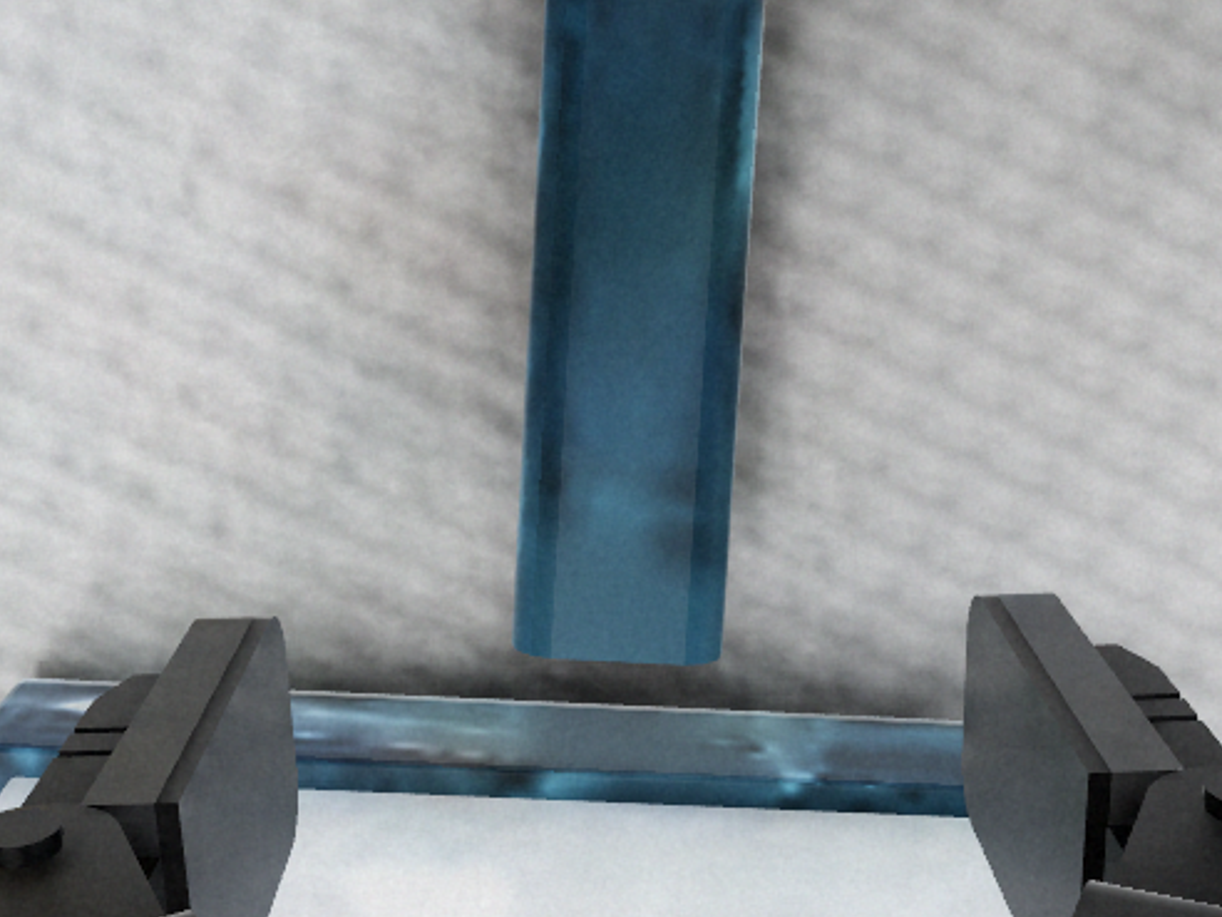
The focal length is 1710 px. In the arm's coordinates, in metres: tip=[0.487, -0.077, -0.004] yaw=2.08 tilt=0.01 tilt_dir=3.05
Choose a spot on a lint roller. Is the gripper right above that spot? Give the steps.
Lint roller: pixel (654, 408)
Going straight down, the gripper lands at: (617, 509)
Gap right in the image ~ 0.005 m
Gap up in the image ~ 0.012 m
Image right, in the arm's axes = (cos(yaw), sin(yaw)) = (cos(2.08), sin(2.08)) = (-0.487, 0.873)
Image up, in the arm's axes = (-sin(yaw), cos(yaw)) = (-0.873, -0.487)
Move = gap right * image right + gap up * image up = 0.005 * (-0.487, 0.873) + 0.012 * (-0.873, -0.487) = (-0.013, -0.001) m
Target = tip + move = (0.487, -0.077) + (-0.013, -0.001) = (0.474, -0.078) m
Distance to move = sqrt((-0.013)**2 + (-0.001)**2) = 0.013 m
Lined up (within 0.02 m)? 0.013 < 0.02, so yes
